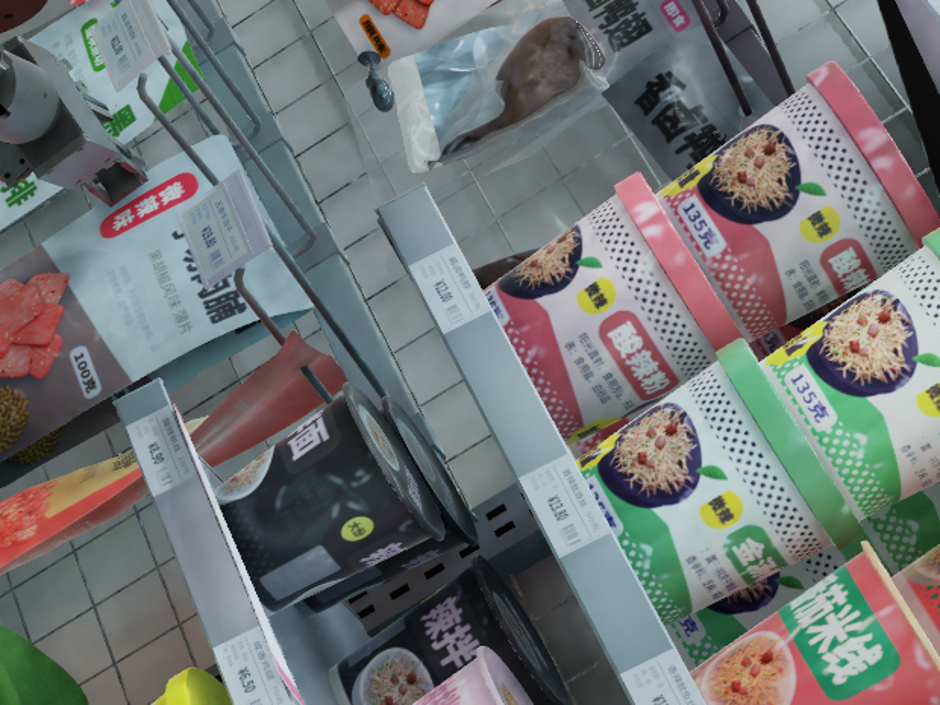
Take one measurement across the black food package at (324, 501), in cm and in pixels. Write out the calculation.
True span ~ 8.1 cm
Edge pixels: (293, 430), (356, 572)
Apparent span = sqrt((356 - 293)**2 + (572 - 430)**2) = 155 px
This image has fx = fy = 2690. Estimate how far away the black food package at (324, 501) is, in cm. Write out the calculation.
Distance = focal length * true span / apparent span = 2690 * 8.1 / 155 = 140.6 cm
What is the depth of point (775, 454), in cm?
125.8
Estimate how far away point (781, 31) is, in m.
1.756
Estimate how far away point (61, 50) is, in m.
1.932
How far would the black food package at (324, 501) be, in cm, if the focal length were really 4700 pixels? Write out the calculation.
Distance = focal length * true span / apparent span = 4700 * 8.1 / 155 = 245.6 cm
